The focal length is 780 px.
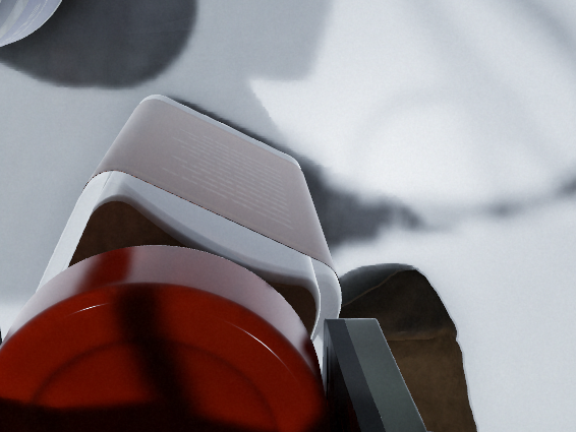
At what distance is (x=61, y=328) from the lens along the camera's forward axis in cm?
8.5

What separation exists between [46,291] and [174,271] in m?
0.017

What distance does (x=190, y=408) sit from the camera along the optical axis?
90mm

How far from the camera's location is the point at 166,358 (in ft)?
0.286

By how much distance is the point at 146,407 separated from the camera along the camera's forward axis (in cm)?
8.9

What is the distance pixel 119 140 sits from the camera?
13.5 centimetres

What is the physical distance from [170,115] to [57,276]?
0.246 ft

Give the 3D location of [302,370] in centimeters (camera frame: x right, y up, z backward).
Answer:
(0.2, -1.8, -8.9)

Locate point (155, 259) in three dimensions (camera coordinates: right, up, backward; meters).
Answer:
(-0.016, -0.005, -0.092)

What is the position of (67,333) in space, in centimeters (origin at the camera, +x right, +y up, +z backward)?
(-2.5, -1.3, -8.5)

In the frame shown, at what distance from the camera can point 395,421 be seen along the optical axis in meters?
0.082

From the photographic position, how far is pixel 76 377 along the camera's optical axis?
8.7cm

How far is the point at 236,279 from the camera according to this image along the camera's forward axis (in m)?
0.094

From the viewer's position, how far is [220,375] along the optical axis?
0.290 feet

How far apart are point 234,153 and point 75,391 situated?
8.1cm
